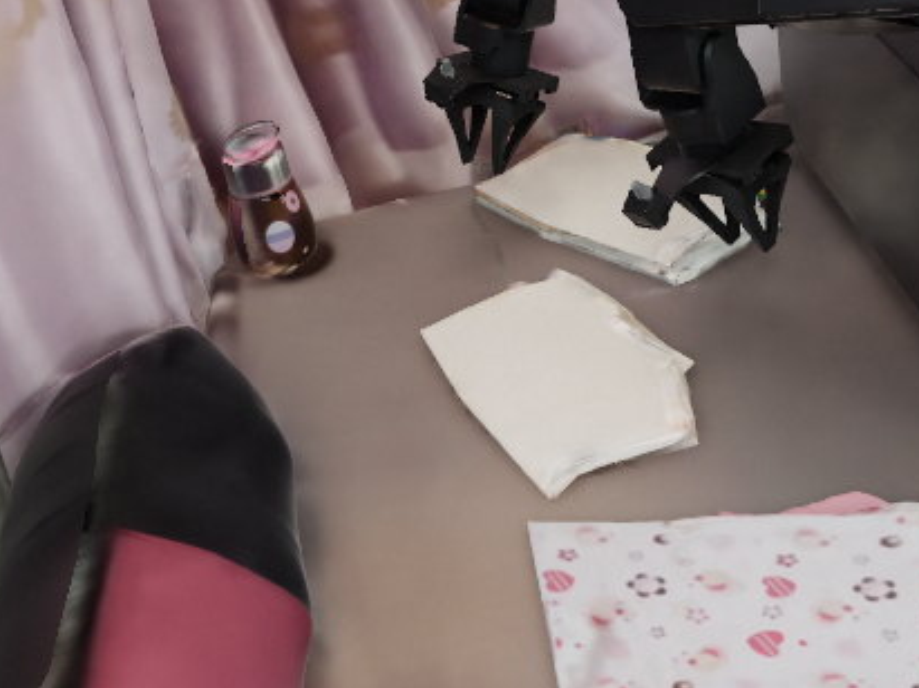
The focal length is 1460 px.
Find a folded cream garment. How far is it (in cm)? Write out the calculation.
Pixel: (569, 342)
Edges: (478, 419), (654, 335)
Span in pixels = √((654 − 478)² + (419 − 335)²) = 195 px
Real span ≈ 16.8 cm
Depth = focal length × real span / span in pixels = 1460 × 16.8 / 195 = 125.8 cm
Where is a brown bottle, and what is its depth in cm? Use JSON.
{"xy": [264, 235], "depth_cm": 142.0}
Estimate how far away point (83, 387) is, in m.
1.054
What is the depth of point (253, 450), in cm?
102.1
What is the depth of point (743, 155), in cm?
111.4
